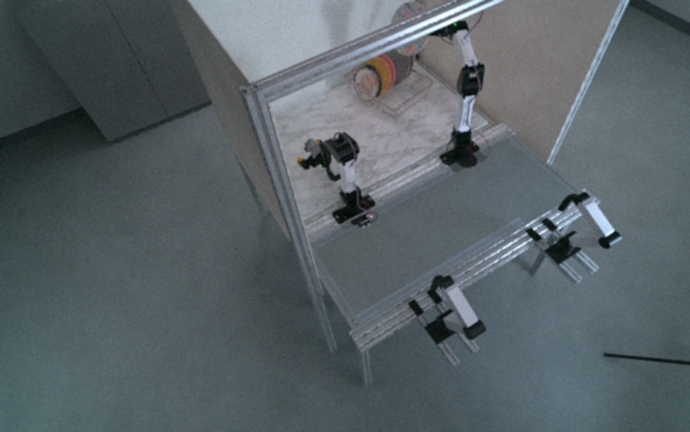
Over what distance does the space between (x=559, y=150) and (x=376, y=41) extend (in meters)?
2.514

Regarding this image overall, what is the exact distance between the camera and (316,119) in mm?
2307

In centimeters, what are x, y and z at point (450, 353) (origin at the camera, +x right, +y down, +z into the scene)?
(38.4, 49.9, 154.9)

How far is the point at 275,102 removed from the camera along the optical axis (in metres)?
2.294

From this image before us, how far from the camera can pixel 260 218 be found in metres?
2.901

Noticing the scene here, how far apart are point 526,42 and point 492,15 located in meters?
0.218

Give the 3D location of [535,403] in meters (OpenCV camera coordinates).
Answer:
(0.950, 0.932, 2.118)

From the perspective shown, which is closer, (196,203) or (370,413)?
(370,413)

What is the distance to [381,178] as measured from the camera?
203.9 centimetres

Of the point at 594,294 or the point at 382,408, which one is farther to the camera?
the point at 594,294

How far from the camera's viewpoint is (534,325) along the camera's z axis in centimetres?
234.1

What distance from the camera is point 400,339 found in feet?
7.717

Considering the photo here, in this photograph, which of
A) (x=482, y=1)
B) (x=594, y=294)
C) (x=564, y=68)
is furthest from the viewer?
(x=594, y=294)

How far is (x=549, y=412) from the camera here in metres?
2.090

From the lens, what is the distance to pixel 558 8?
1.613 meters

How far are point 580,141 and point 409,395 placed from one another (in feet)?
7.170

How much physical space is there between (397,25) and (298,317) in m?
1.832

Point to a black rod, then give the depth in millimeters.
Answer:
[619, 356], 2148 millimeters
